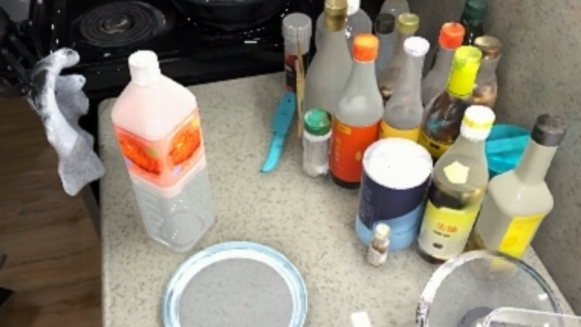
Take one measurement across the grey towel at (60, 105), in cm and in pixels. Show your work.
True span ≈ 19.0 cm
Opposite edges: (47, 56), (82, 187)
Span in the image = √((82 − 47)² + (187 − 56)²) = 136 px
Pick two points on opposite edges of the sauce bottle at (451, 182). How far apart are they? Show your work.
True span ≈ 6.5 cm
Opposite edges: (431, 175), (484, 194)
Span in the image = √((484 − 431)² + (194 − 175)²) = 56 px
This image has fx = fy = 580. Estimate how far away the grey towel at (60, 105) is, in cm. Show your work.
Depth = focal length × true span ÷ span in the image = 580 × 19.0 ÷ 136 = 81.0 cm
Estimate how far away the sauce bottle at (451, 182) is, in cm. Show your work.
Depth = focal length × true span ÷ span in the image = 580 × 6.5 ÷ 56 = 67.3 cm
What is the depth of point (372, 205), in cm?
76.2
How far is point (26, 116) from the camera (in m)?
2.344
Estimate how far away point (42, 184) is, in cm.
209.8
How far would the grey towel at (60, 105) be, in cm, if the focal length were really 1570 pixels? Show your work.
Depth = focal length × true span ÷ span in the image = 1570 × 19.0 ÷ 136 = 219.3 cm
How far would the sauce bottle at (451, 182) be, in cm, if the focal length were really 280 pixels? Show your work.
Depth = focal length × true span ÷ span in the image = 280 × 6.5 ÷ 56 = 32.5 cm
